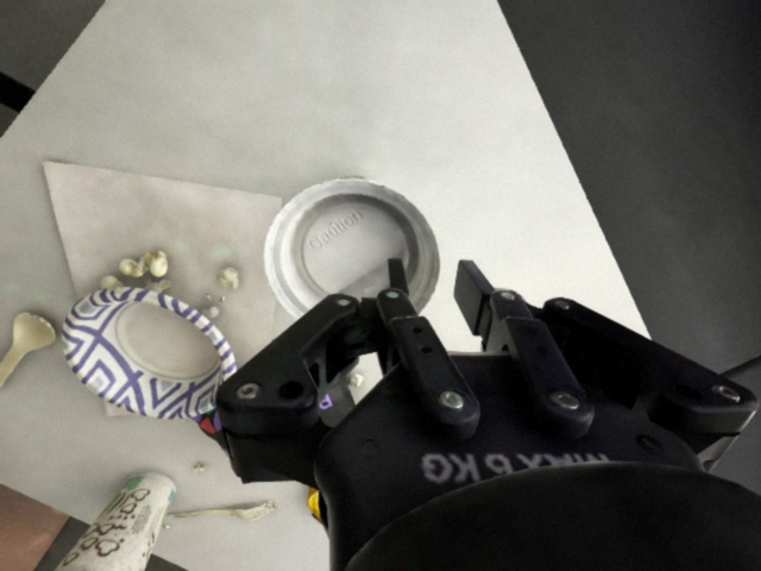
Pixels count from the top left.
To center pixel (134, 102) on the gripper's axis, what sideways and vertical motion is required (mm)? Aligning the claw with pixel (134, 102) in gripper coordinates takes 201 millimeters left and 83 millimeters up.
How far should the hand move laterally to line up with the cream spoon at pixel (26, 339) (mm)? Close to 370 millimeters left.
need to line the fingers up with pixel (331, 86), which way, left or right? It's left for pixel (331, 86).
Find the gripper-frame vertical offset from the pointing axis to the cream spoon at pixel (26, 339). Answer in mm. In the tool frame, the vertical correction needed to align with the cream spoon at pixel (26, 339) is 122 millimeters down.
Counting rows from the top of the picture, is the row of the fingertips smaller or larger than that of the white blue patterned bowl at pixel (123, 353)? The row number is smaller for the fingertips.
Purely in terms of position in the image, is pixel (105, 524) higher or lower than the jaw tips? In the image, pixel (105, 524) appears lower than the jaw tips.
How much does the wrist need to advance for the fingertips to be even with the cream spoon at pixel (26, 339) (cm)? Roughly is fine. 13 centimeters or so.
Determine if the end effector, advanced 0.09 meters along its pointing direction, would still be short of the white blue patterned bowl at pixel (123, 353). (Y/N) Y.
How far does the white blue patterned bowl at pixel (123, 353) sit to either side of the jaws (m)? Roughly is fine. Roughly 0.28 meters left for the white blue patterned bowl at pixel (123, 353).
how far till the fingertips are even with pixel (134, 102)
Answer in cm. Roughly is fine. Still 13 centimeters.
